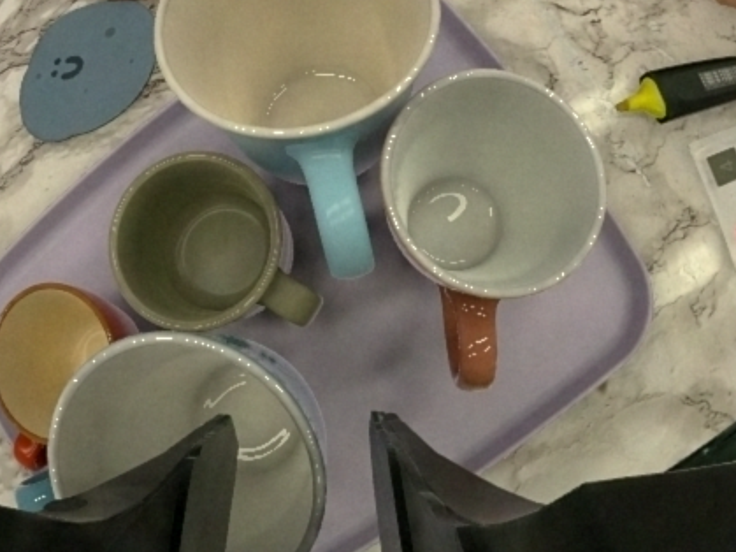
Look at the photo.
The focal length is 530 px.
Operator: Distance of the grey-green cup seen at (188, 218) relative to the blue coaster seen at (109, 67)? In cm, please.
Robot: 10.2
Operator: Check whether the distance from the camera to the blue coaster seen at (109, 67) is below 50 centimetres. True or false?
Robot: true
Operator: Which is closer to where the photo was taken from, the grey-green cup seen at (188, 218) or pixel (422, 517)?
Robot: pixel (422, 517)
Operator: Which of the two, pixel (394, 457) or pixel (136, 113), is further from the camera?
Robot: pixel (136, 113)
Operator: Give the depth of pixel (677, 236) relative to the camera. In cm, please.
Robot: 24.0
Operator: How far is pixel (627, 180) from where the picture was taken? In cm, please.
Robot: 24.2
